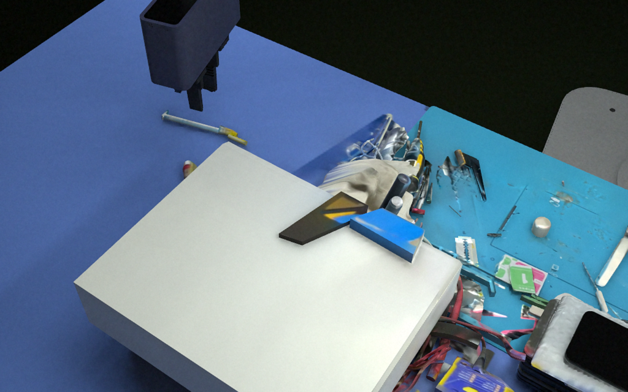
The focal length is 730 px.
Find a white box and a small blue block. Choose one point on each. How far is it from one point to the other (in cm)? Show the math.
White box: pixel (224, 274), depth ≈ 64.8 cm
Small blue block: pixel (378, 228), depth ≈ 66.8 cm
Offset in the image plane ≈ 14.3 cm
Depth offset = 66.8 - 64.8 = 2.0 cm
Straight-line distance = √(offset in the image plane² + depth offset²) = √(14.3² + 2.0²) = 14.4 cm
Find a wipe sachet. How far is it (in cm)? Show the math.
Location: (516, 276)
Opposite edges: (509, 278), (533, 278)
Size in pixels = 533 - 509 = 24 px
True size ≈ 2.6 cm
Depth = focal length · true size / size in pixels = 730 · 2.6 / 24 = 79.1 cm
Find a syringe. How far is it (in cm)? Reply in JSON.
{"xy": [220, 131], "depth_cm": 92.2}
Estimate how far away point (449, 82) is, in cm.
213.9
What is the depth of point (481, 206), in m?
0.855
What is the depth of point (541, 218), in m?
0.824
